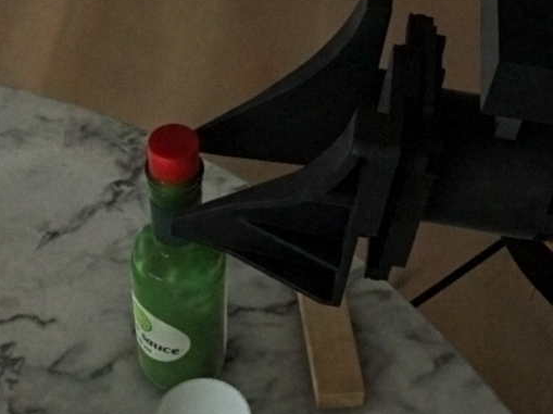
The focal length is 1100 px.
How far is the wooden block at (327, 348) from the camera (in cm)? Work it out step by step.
Real size ≈ 2.6 cm
Edge pixels: (307, 352), (355, 344)
Apparent size = √((355 - 307)² + (352 - 344)²) = 49 px
Depth = focal length · real size / apparent size = 1100 · 2.6 / 49 = 58.4 cm
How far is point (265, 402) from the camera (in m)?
0.597
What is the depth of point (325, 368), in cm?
59.3
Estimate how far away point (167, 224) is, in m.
0.509
